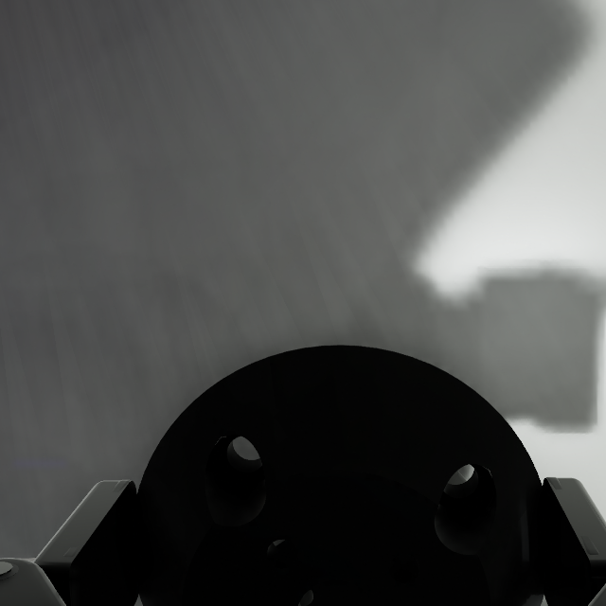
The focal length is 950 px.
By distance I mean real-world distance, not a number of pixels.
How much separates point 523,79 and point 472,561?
0.11 metres

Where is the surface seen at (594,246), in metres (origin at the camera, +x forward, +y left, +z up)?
(0.203, -0.063, 0.012)

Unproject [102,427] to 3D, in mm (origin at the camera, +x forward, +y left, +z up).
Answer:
(219, 46, -29)

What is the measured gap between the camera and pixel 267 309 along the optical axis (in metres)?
0.21

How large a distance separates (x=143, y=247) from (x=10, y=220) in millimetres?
29

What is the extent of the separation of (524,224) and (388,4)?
54 millimetres

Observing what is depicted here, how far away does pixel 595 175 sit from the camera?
200 millimetres

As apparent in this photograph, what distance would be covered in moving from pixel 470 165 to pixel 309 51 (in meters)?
0.04

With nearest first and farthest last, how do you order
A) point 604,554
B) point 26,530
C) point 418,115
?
point 604,554
point 418,115
point 26,530

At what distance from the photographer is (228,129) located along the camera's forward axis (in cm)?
20.6

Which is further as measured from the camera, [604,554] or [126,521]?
[126,521]

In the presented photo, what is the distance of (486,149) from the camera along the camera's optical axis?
20.1 centimetres

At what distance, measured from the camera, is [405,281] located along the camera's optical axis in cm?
20.8

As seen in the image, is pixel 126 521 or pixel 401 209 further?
pixel 401 209

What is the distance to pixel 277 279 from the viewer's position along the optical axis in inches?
8.27

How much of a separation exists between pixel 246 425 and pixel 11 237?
0.301 feet

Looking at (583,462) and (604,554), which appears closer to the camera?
(604,554)

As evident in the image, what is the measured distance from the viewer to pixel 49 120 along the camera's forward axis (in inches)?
8.22

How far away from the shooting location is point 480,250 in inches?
8.07

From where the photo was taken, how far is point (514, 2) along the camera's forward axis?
0.20 meters

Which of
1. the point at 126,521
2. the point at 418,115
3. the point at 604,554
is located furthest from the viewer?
the point at 418,115

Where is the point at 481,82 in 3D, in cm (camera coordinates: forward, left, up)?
(19.9, -3.8, 4.6)

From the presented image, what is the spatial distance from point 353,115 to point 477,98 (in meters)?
0.03
